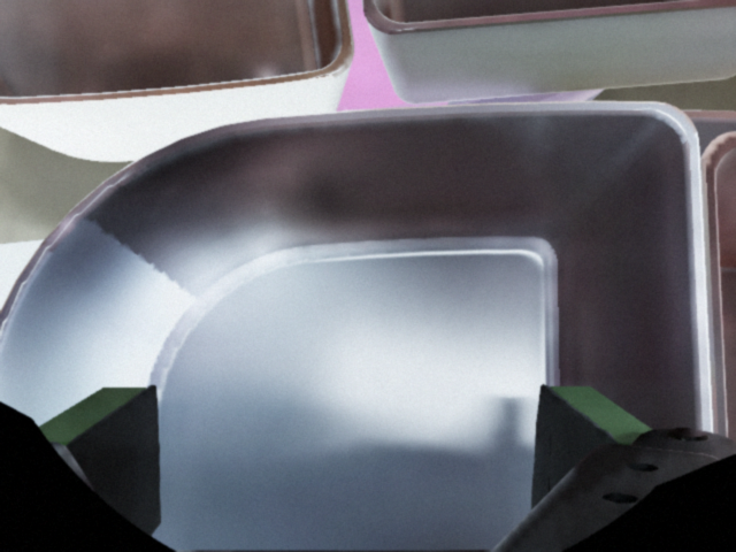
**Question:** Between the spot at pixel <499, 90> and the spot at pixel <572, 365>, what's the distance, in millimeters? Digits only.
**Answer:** 72

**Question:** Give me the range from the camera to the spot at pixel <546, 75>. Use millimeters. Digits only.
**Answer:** 189

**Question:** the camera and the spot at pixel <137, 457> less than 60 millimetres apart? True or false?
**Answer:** false

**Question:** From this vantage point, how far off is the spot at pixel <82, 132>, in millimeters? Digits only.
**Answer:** 173

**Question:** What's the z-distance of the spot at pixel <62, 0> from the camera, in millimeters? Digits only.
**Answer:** 214

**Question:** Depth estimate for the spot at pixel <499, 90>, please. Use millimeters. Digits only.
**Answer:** 200

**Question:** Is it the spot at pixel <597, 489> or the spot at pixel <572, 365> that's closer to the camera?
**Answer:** spot at pixel <597, 489>

